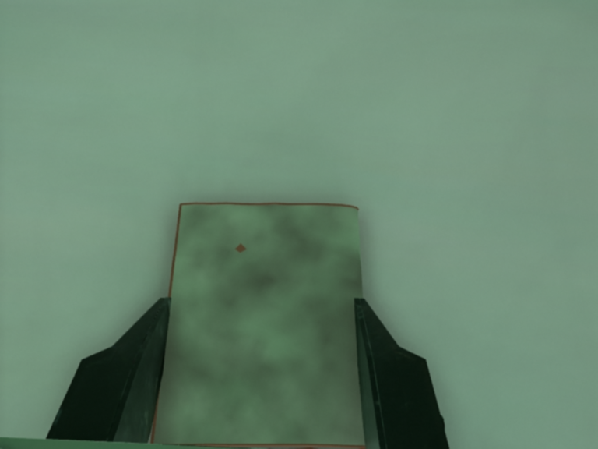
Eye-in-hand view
What's the range from the camera to the spot at (234, 364)? Give it in cm. Tell me briefly.
Answer:
Looks like 16.0 centimeters.
How far is the spot at (256, 380) to the spot at (352, 431)? Give it in cm. Tell me briefly.
Answer:
2.6 centimeters or so.
What's the distance to the spot at (145, 323) from the camera position? Give it in cm. Answer in a sentence.
Answer:
I'd estimate 15.2 centimeters.
What depth does the camera see the spot at (83, 426) at? Give it in cm. Answer in a sentence.
Answer:
I'd say 11.9 centimeters.
How far is the spot at (254, 276) from where the picture was taken? Give it in cm. Tell me briefly.
Answer:
17.2 centimeters.
Which one is more distant from the lens: the spot at (212, 255) or the spot at (352, 431)? Answer in a sentence.
Answer:
The farther one is the spot at (212, 255).
